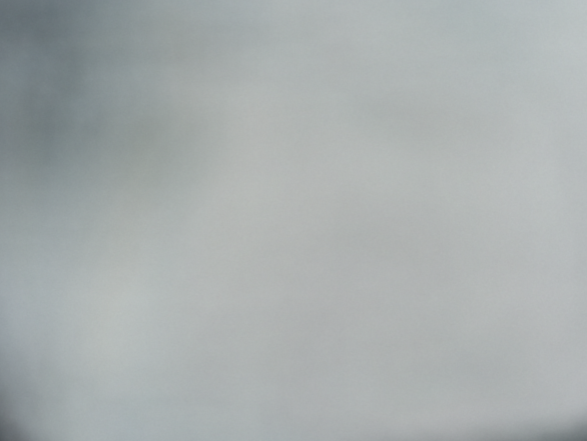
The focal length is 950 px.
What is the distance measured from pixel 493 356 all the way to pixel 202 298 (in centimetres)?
3.1

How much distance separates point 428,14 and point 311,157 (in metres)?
0.017

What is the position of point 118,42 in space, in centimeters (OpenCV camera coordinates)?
(-1.6, -1.6, 8.9)

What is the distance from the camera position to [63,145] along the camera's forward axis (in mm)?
94

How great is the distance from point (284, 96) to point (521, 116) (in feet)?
0.070

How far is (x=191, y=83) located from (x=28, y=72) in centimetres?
1.6

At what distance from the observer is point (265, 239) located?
0.309 feet

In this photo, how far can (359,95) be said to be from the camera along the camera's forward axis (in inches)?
3.37

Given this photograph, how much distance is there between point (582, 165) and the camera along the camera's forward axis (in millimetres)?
85

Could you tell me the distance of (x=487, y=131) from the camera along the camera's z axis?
8.5cm

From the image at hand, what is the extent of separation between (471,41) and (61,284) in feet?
0.159

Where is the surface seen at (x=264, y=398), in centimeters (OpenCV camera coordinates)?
(-0.3, 1.9, 10.4)

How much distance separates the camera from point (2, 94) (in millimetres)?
94

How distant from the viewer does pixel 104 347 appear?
10.2 cm

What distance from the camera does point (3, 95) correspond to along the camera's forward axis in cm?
9.4

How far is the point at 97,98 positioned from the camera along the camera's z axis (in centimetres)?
9.1

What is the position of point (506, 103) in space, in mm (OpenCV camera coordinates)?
(19, -10, 83)
